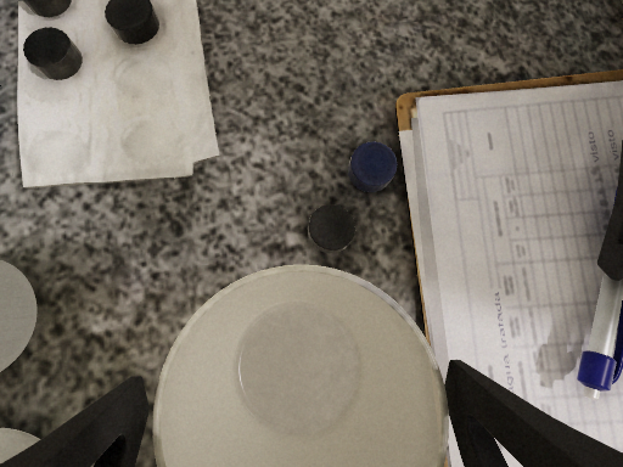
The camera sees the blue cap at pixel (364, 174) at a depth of 198 millimetres.
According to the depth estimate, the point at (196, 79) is 216 millimetres from the camera.
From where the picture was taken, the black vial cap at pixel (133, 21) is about 208 millimetres away.
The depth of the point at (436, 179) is 203 millimetres.
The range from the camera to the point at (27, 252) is 196 millimetres.
